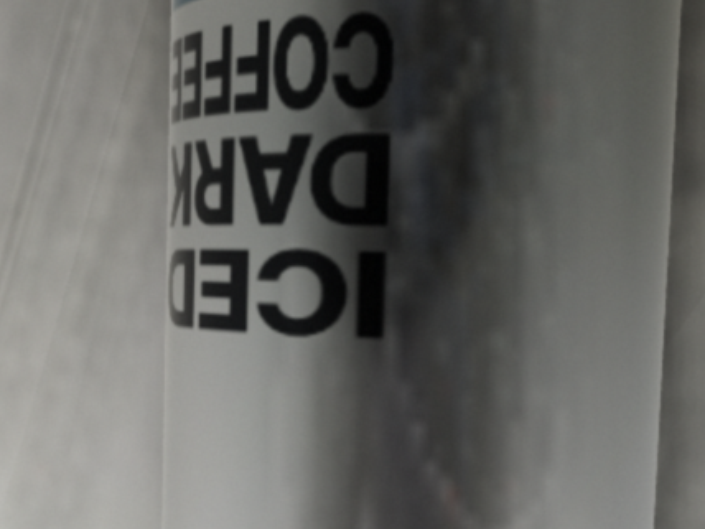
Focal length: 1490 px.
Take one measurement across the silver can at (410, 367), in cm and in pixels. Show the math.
True size ≈ 5.3 cm
Edges: (165, 364), (662, 372)
Apparent size = sqrt((662 - 165)^2 + (372 - 364)^2) = 497 px
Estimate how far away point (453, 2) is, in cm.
14.1
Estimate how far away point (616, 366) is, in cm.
15.1
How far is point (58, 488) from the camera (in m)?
0.22
